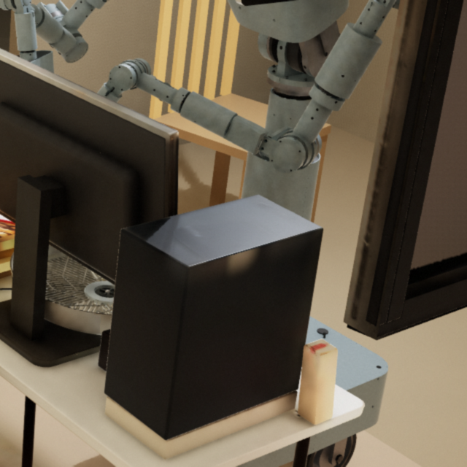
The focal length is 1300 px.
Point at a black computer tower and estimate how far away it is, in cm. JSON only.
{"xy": [174, 387], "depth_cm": 200.7}
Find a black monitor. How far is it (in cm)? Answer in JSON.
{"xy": [88, 205], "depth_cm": 223.2}
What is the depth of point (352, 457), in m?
3.350
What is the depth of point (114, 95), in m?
2.492
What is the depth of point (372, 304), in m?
2.035
